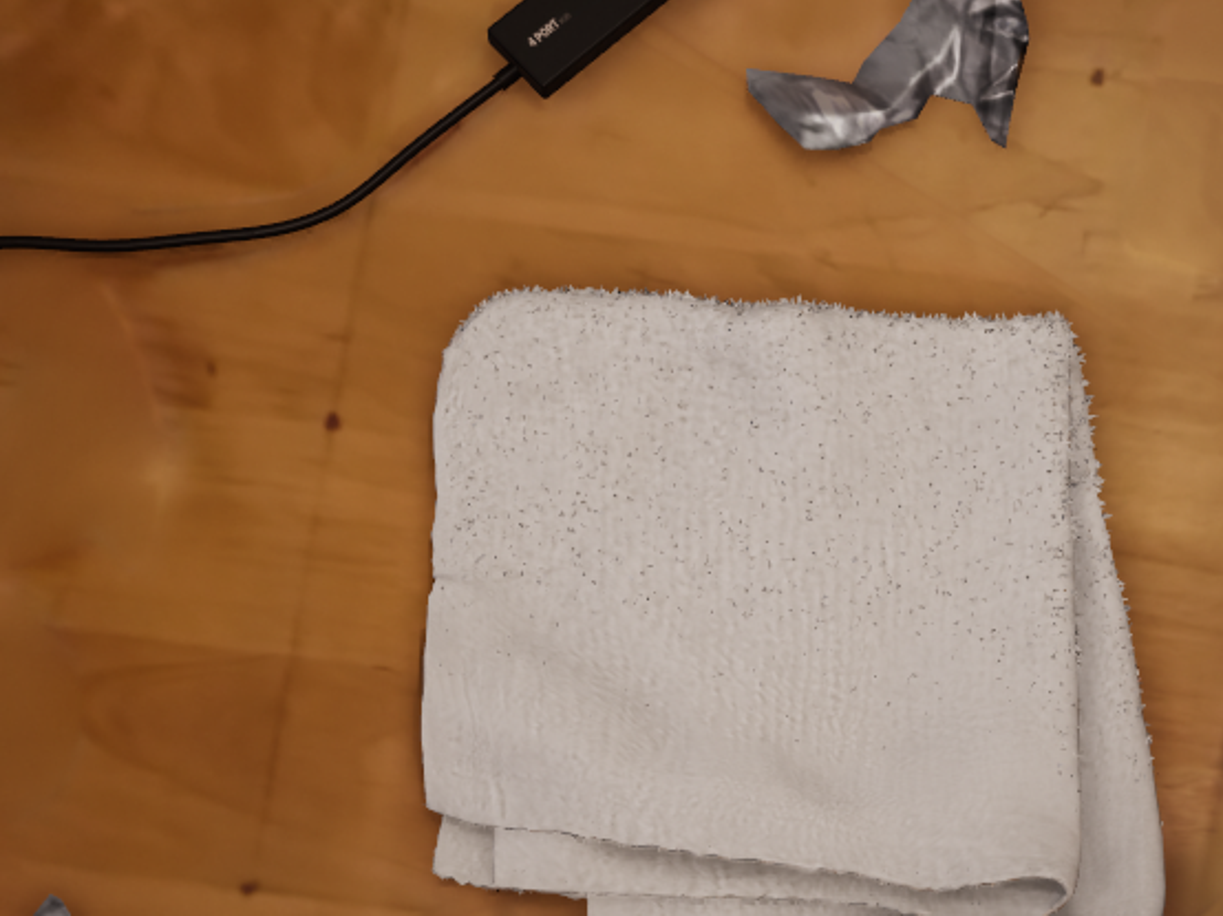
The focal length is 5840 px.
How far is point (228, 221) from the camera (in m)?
1.853
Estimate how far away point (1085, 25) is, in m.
1.878
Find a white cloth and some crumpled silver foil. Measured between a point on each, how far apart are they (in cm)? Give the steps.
White cloth: pixel (950, 711), depth ~ 178.1 cm
Crumpled silver foil: pixel (983, 58), depth ~ 186.7 cm
Offset across the image ~ 20.4 cm
Depth offset = 186.7 - 178.1 = 8.6 cm
Total distance = sqrt(offset across the image**2 + depth offset**2) = sqrt(20.4**2 + 8.6**2) = 22.1 cm
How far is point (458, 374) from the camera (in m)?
1.813
